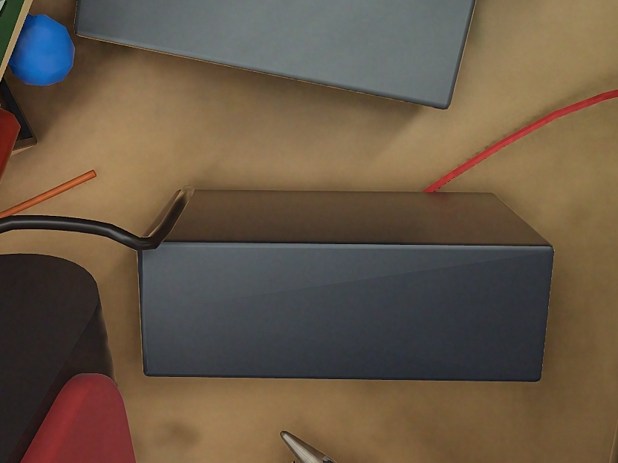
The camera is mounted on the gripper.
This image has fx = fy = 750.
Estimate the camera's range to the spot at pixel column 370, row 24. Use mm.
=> 91 mm
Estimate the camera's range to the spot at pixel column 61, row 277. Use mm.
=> 83 mm
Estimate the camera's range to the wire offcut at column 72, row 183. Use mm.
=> 111 mm
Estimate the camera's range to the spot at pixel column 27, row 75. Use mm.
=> 79 mm
